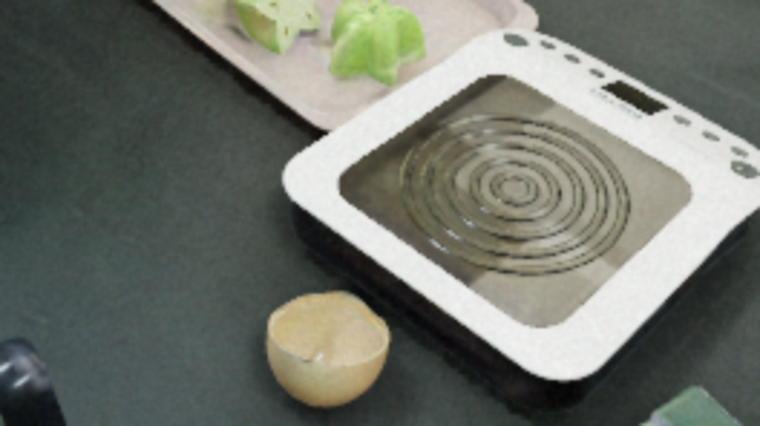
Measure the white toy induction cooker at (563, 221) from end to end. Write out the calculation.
True size: about 15.5 cm
Edge pixels: (391, 93), (676, 306)
Size in the image = sqrt((676 - 391)^2 + (306 - 93)^2) = 356 px
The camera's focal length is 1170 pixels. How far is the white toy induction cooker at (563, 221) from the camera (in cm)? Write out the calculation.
Depth = focal length * true size / size in the image = 1170 * 15.5 / 356 = 50.9 cm
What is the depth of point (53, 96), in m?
0.554
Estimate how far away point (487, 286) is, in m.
0.439
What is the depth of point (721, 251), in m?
0.488
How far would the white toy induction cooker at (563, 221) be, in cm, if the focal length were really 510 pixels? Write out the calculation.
Depth = focal length * true size / size in the image = 510 * 15.5 / 356 = 22.2 cm
